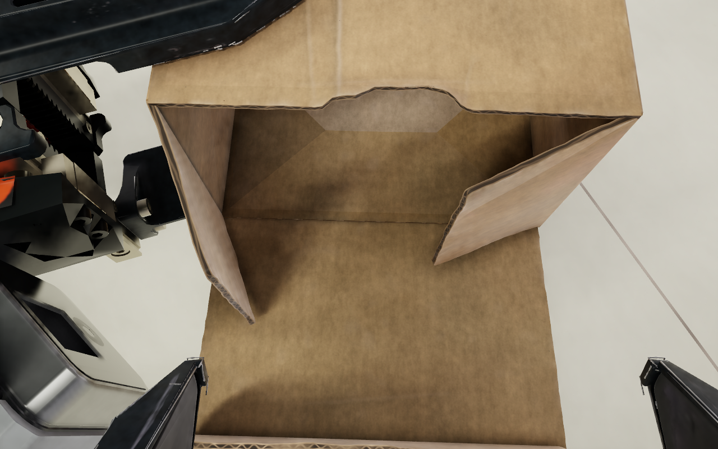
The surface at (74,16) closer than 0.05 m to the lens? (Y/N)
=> N
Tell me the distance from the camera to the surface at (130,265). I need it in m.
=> 0.274
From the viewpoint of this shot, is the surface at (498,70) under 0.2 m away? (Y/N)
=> Y
